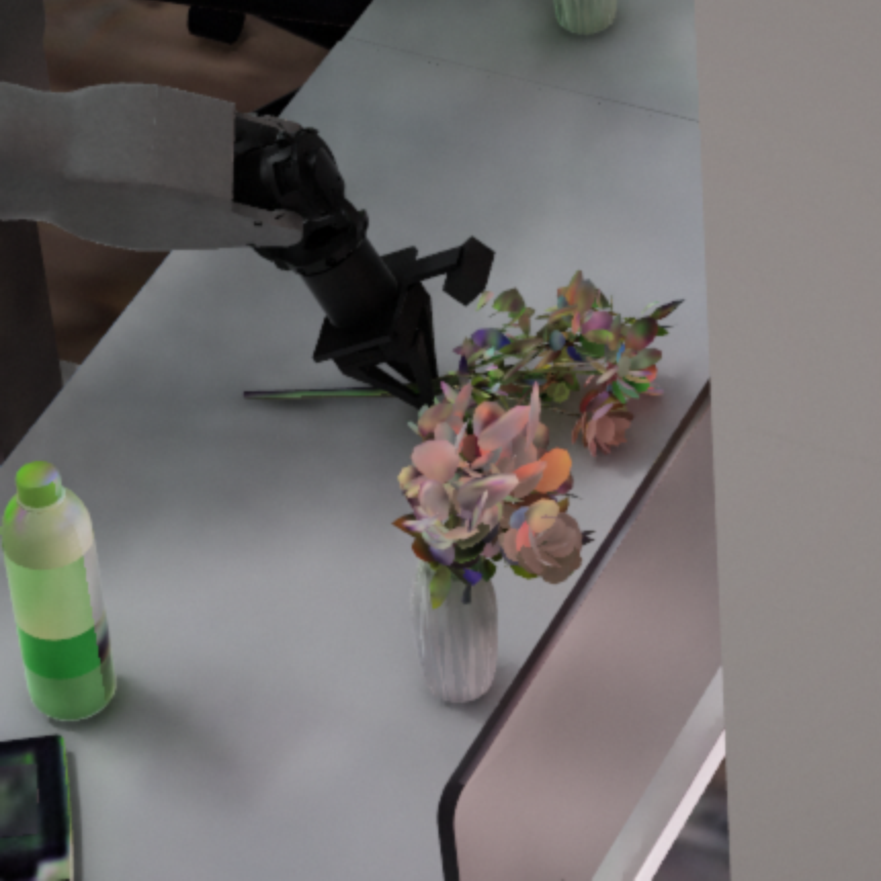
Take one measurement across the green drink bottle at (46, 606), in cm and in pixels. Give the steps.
Actual size ≈ 6.3 cm
Edge pixels: (14, 612), (104, 597)
Size in the image = √((104 − 14)² + (612 − 597)²) = 91 px
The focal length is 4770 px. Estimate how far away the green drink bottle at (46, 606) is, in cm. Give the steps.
Distance = focal length × actual size / size in the image = 4770 × 6.3 / 91 = 330.2 cm
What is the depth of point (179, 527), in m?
3.496
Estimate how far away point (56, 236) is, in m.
4.957
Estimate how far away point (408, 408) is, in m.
3.586
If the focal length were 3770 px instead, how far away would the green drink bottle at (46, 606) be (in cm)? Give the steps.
Distance = focal length × actual size / size in the image = 3770 × 6.3 / 91 = 261.0 cm
